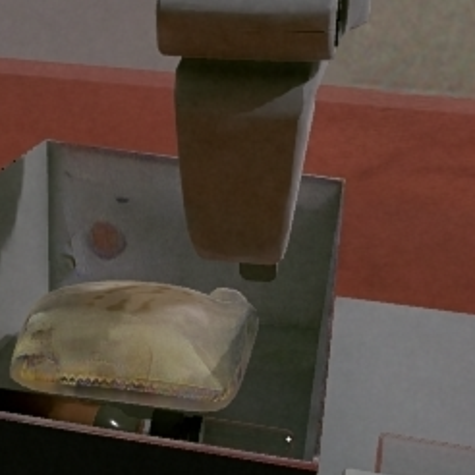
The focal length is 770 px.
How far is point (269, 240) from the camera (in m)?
0.284
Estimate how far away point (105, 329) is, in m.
0.490
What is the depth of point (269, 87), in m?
0.270
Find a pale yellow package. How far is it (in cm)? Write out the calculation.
Pixel: (130, 338)
Endpoints: (23, 326), (250, 354)
Apparent span = sqrt((250 - 23)^2 + (354 - 326)^2) = 229 px
True span ≈ 15.1 cm
Depth = focal length * true span / apparent span = 770 * 15.1 / 229 = 50.8 cm
